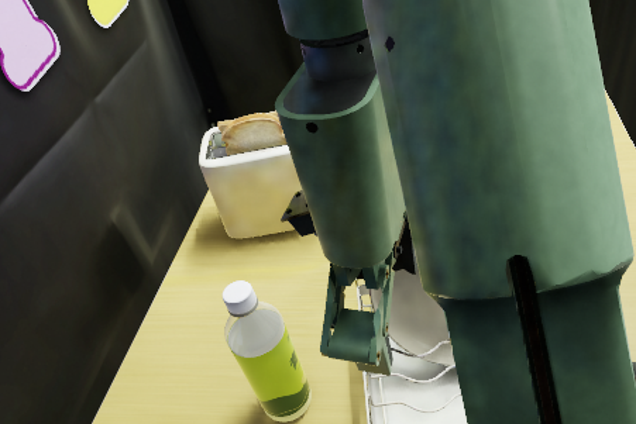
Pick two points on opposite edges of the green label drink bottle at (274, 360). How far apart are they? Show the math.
Physical size: about 6.1 cm
Edges: (245, 376), (295, 350)
Size in the image = sqrt((295 - 245)^2 + (376 - 350)^2) = 56 px
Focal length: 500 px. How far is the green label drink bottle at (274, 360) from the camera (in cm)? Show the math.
Depth = focal length * physical size / size in the image = 500 * 6.1 / 56 = 54.5 cm
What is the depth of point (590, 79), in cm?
13.0
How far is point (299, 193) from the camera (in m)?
0.32
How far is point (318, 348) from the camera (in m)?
0.69
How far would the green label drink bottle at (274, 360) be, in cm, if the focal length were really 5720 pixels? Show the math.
Depth = focal length * physical size / size in the image = 5720 * 6.1 / 56 = 623.1 cm
